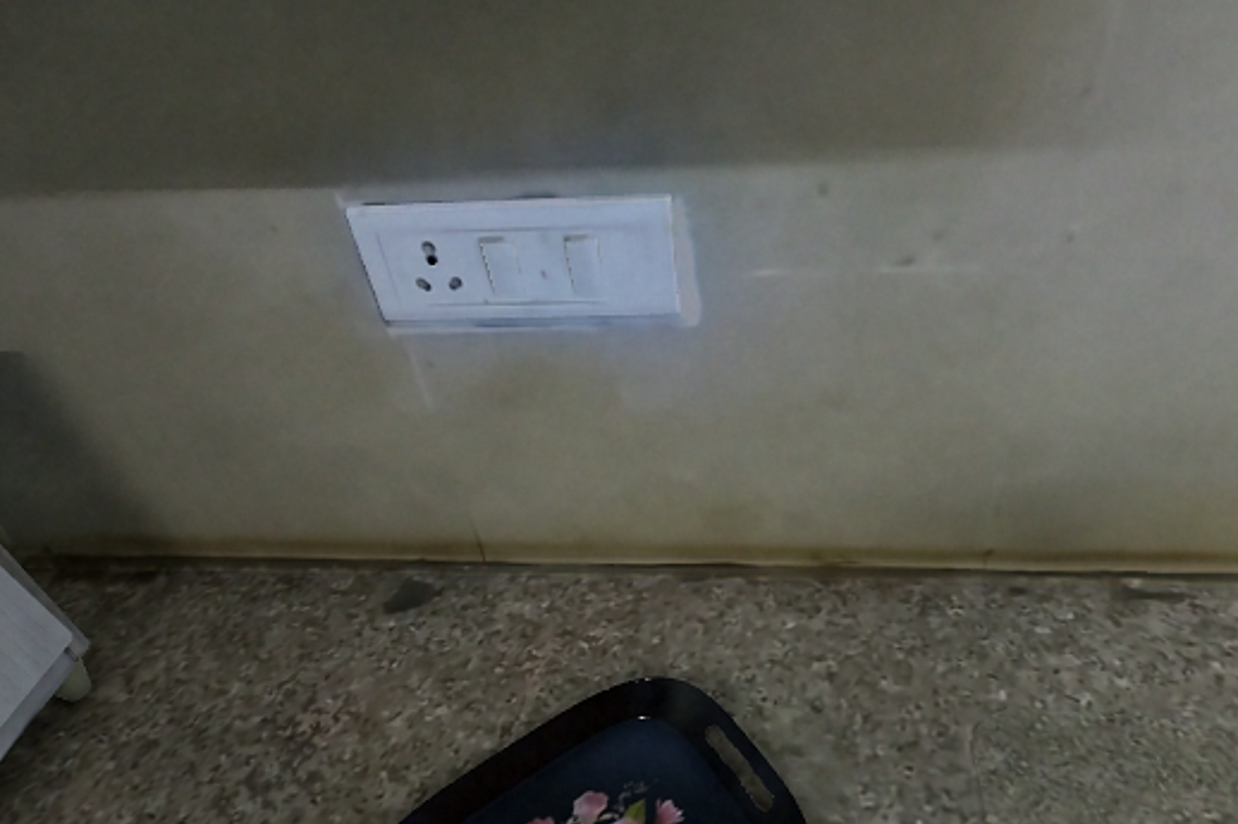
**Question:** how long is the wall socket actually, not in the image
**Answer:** Estimated 21.3 centimetres.

